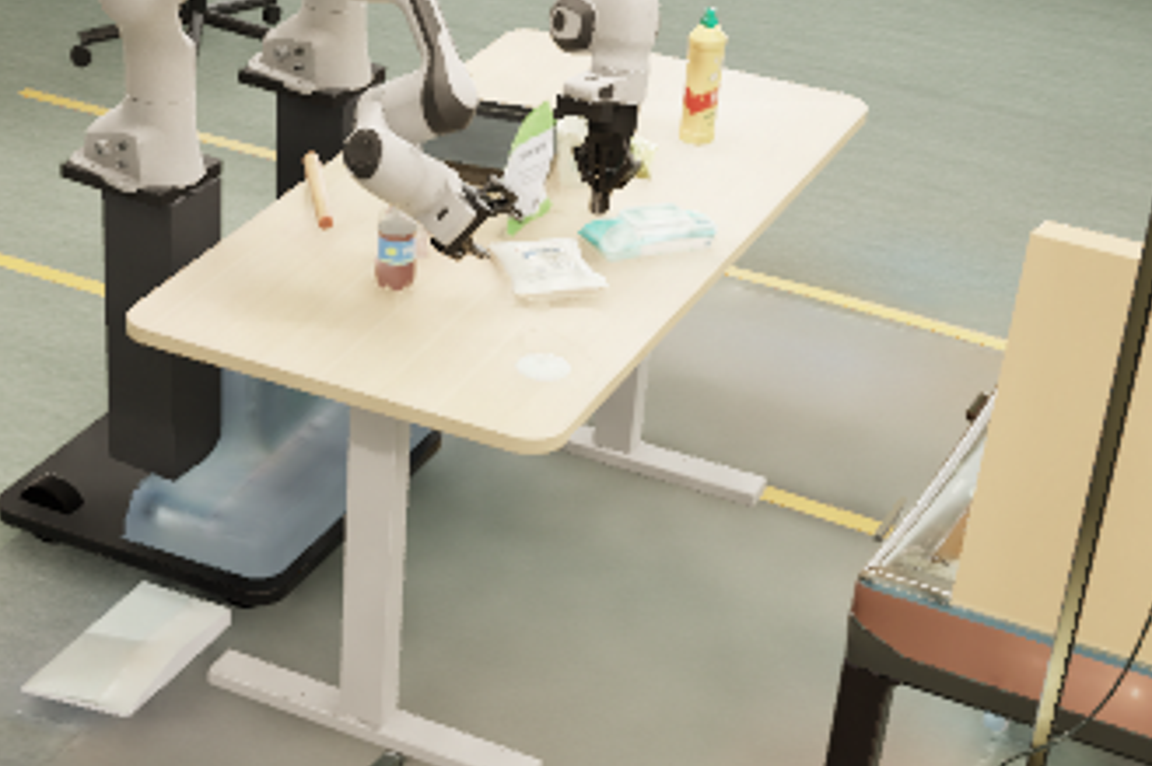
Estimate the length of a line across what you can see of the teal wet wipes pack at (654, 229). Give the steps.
True size ~ 20.5 cm
Endpoints: (582, 239), (714, 222)
Apparent size = sqrt((714 - 582)**2 + (239 - 222)**2) = 133 px
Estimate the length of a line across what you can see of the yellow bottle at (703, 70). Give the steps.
True size ~ 20.2 cm
Endpoints: (695, 146), (708, 28)
Apparent size = sqrt((708 - 695)**2 + (146 - 28)**2) = 119 px
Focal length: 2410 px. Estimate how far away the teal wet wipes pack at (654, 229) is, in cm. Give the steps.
Depth = focal length * true size / apparent size = 2410 * 20.5 / 133 = 371.5 cm
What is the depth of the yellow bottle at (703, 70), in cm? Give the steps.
Depth = focal length * true size / apparent size = 2410 * 20.2 / 119 = 409.1 cm
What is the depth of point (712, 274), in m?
3.671
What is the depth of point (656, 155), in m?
4.038
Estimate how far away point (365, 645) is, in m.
3.793
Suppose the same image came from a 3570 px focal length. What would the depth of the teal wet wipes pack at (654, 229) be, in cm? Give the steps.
Depth = focal length * true size / apparent size = 3570 * 20.5 / 133 = 550.3 cm
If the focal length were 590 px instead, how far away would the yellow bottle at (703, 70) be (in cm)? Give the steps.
Depth = focal length * true size / apparent size = 590 * 20.2 / 119 = 100.2 cm
